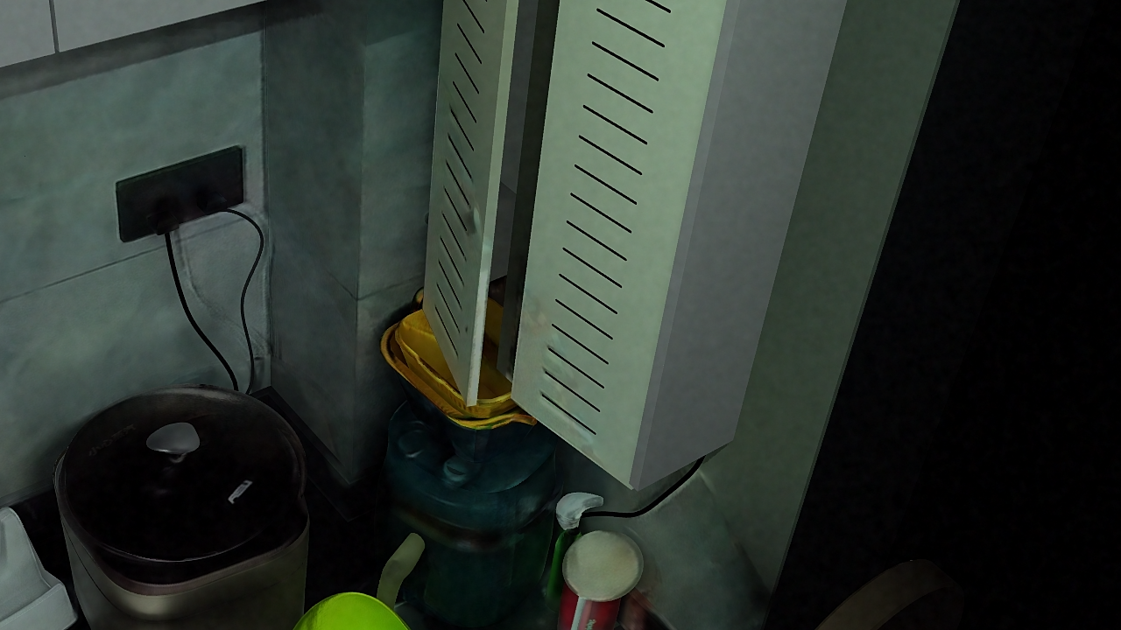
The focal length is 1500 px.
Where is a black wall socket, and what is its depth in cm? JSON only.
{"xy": [205, 171], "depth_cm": 192.5}
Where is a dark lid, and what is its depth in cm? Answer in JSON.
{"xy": [186, 473], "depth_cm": 182.5}
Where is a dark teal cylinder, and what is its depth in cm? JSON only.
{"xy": [431, 521], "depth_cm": 193.5}
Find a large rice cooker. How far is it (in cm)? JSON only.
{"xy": [259, 588], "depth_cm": 182.4}
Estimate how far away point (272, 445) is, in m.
1.904
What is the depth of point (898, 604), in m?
1.723
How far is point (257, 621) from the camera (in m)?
1.865
